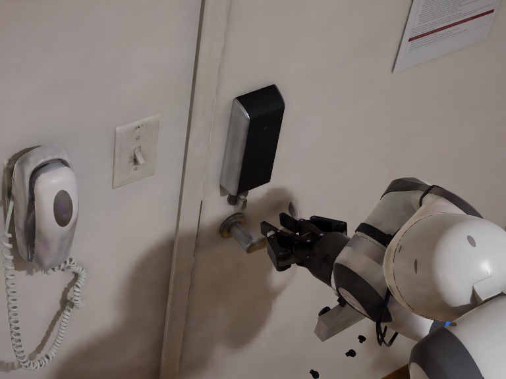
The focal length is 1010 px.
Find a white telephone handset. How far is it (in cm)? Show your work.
Location: (56, 245)
Opposite edges: (35, 216), (78, 216)
Size in the image = 78 - 35 = 43 px
Actual size ≈ 5.4 cm
Depth = focal length × actual size / size in the image = 1010 × 5.4 / 43 = 126.8 cm
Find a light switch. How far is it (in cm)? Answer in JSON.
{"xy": [136, 141], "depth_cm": 136.9}
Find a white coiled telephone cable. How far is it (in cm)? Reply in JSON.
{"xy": [80, 304], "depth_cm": 148.3}
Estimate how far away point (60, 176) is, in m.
1.217
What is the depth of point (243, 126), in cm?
145.3
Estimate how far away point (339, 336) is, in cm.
223.7
